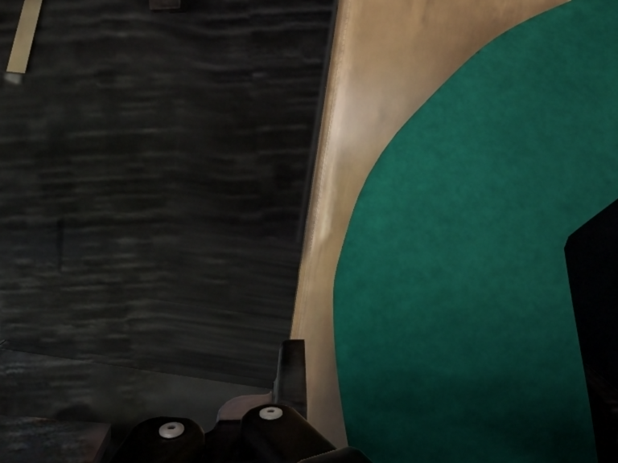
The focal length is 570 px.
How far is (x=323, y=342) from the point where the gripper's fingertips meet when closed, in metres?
0.04

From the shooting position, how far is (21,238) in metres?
1.25

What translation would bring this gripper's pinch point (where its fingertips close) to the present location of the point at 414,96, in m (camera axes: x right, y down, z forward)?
(0.002, -0.079, 0.008)

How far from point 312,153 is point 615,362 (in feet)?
3.46

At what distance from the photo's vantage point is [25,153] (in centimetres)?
120.6

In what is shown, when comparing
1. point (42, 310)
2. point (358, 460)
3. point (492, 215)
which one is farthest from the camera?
point (42, 310)

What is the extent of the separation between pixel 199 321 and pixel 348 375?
120.6 centimetres

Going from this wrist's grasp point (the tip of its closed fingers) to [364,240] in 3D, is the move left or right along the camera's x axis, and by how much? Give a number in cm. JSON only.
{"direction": "left", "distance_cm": 1.8}

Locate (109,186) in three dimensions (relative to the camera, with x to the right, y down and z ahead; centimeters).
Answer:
(-43.0, -9.6, 122.0)

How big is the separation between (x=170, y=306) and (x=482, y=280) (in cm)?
122.7

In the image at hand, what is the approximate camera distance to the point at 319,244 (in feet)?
0.60

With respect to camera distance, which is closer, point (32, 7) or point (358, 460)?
point (358, 460)

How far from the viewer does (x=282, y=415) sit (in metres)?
0.11

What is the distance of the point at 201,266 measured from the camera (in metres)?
1.26

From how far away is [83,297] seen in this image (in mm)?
1276

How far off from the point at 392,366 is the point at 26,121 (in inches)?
49.67

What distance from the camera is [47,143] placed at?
120.1 cm

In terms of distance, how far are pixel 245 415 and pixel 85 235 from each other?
48.44 inches

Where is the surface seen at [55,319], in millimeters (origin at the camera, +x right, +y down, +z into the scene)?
(-578, 200, 1289)

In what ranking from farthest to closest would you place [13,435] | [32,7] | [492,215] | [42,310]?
[42,310], [32,7], [13,435], [492,215]

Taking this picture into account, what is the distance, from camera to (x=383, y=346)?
118 mm

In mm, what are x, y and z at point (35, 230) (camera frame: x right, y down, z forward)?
(-599, -3, 1243)

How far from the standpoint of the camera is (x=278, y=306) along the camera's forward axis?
50.19 inches

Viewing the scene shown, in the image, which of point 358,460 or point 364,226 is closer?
point 358,460

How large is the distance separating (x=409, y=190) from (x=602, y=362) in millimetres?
92

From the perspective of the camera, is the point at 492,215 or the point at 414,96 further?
the point at 414,96

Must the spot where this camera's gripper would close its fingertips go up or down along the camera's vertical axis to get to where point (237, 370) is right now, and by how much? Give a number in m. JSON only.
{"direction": "down", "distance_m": 0.283}
